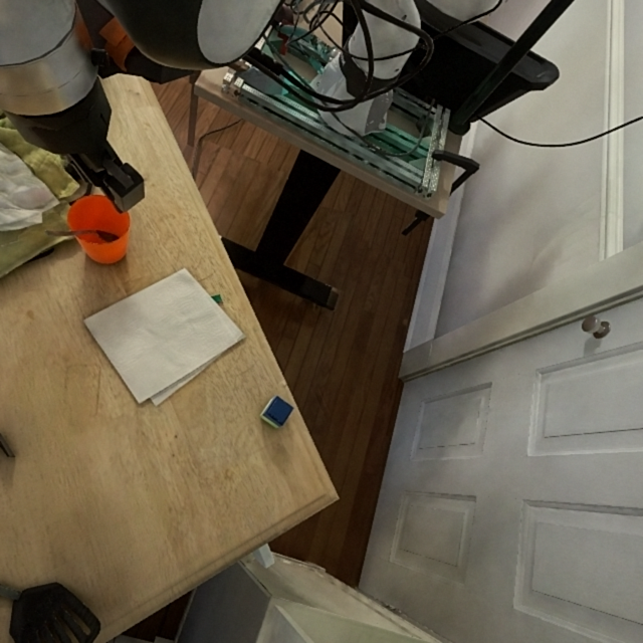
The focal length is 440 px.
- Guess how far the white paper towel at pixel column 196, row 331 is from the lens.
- 2.2ft
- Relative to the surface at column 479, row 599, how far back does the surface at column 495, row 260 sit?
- 1.8ft
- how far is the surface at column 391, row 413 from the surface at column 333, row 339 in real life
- 1.3ft
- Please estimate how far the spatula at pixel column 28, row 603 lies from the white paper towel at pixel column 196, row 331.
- 1.3ft
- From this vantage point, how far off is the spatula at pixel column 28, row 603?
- 1.7ft
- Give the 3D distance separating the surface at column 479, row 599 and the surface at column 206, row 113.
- 6.5ft
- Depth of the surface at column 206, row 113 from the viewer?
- 6.3ft
